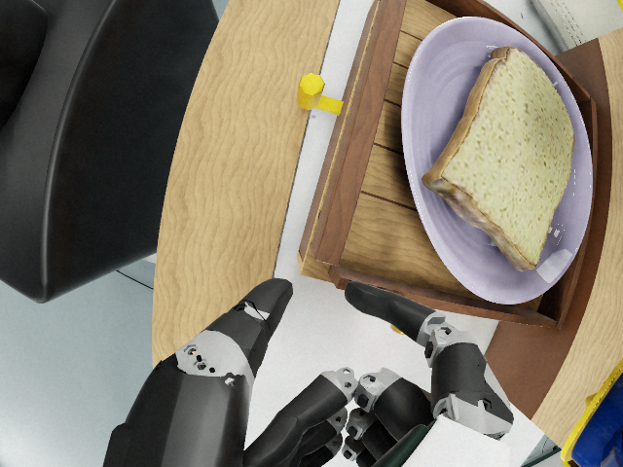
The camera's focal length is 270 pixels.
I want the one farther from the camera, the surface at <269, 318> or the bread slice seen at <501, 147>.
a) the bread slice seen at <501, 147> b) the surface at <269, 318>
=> a
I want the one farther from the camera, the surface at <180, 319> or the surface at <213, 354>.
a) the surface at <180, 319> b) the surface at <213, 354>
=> a
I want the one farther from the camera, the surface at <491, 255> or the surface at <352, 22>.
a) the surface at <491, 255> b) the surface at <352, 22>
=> b
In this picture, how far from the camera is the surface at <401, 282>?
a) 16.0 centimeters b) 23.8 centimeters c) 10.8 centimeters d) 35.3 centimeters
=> a
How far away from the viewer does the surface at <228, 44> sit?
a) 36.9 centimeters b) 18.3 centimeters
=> b
